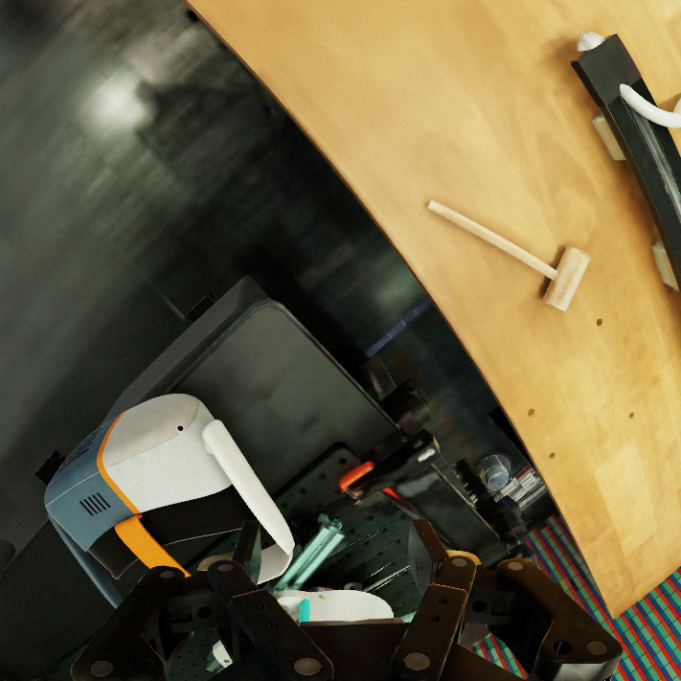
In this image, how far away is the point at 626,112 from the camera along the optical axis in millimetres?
341

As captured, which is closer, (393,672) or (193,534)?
(393,672)

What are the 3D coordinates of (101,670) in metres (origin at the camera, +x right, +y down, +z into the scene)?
(-0.055, 0.076, 0.075)

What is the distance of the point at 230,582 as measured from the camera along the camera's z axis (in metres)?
0.122

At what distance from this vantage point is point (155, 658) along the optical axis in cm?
8.4

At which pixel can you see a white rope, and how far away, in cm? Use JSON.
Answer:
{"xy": [651, 112], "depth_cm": 32.8}

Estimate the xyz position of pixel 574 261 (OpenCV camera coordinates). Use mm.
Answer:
(231, -82, 409)

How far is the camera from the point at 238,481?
1.081 feet

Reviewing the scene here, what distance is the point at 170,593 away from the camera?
0.378 feet

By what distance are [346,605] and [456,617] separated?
1.223 feet

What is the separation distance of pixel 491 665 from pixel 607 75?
1.505ft

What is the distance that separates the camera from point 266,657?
8.8 cm

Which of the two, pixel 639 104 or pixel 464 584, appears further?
pixel 639 104

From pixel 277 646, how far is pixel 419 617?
0.038 m

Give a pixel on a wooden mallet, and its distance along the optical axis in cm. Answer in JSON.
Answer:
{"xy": [565, 289], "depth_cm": 41.5}

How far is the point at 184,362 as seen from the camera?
410 mm

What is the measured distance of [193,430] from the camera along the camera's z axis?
32.2 centimetres

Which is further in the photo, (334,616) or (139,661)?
(334,616)

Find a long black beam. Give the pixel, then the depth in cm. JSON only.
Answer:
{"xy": [666, 187], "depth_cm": 36.9}

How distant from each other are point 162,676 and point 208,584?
0.049 metres
